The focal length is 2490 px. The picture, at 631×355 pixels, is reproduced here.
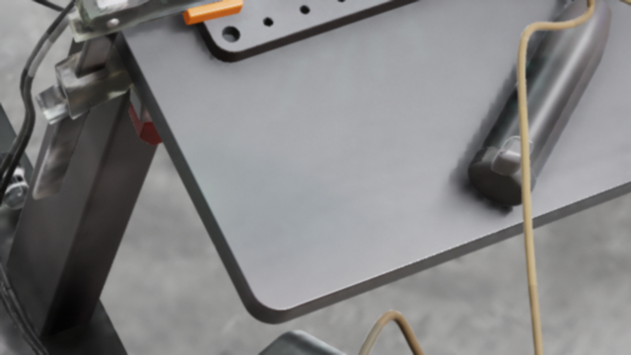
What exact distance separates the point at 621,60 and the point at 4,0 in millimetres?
985

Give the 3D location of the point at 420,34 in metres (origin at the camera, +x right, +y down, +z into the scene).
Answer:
(0.065, -0.089, 1.543)

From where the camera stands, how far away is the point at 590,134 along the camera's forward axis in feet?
5.042

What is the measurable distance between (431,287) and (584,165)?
0.858 meters

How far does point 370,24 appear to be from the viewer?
1538 millimetres

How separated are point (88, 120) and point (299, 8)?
1.290 feet

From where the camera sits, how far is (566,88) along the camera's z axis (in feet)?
4.930

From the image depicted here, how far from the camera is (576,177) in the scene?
152.1cm

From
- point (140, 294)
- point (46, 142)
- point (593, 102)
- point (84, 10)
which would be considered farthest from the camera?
point (140, 294)

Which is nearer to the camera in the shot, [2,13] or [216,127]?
[216,127]

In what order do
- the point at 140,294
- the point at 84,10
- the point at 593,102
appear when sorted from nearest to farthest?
the point at 84,10
the point at 593,102
the point at 140,294

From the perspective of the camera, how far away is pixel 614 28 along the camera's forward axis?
1576 mm

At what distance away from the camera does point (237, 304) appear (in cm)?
232.1

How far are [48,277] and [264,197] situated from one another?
0.653 metres

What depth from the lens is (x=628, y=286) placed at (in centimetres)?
242.4

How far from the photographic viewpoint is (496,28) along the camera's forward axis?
1557mm

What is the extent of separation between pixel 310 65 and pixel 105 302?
0.820 meters

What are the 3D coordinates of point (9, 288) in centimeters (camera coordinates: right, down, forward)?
(-26.3, 9.5, 214.4)

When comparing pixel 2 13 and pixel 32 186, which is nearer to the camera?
pixel 32 186

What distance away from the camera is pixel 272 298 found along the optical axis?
1.440 m

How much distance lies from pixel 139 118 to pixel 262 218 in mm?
173

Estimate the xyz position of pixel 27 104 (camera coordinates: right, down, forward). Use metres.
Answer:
(-0.225, -0.057, 1.941)

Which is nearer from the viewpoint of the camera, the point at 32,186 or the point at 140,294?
the point at 32,186
